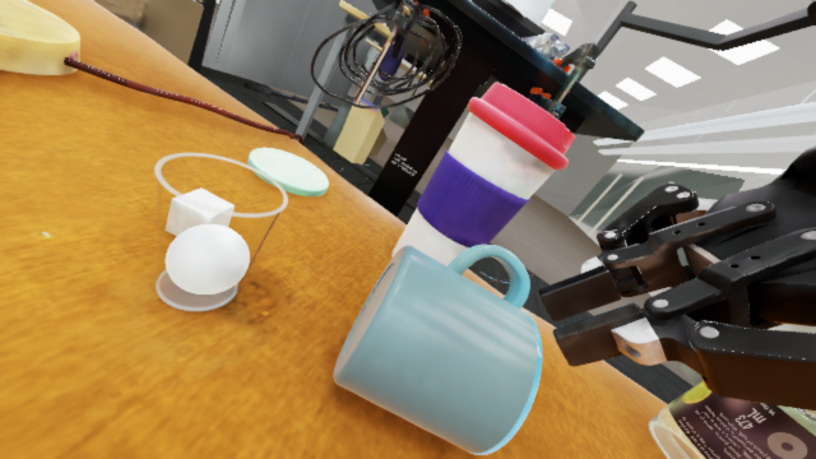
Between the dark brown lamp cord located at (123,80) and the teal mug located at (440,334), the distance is 354 mm.
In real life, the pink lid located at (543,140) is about 78 mm long.
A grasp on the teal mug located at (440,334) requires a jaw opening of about 96 mm.
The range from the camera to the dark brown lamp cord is 269 mm.
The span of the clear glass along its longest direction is 79 mm.
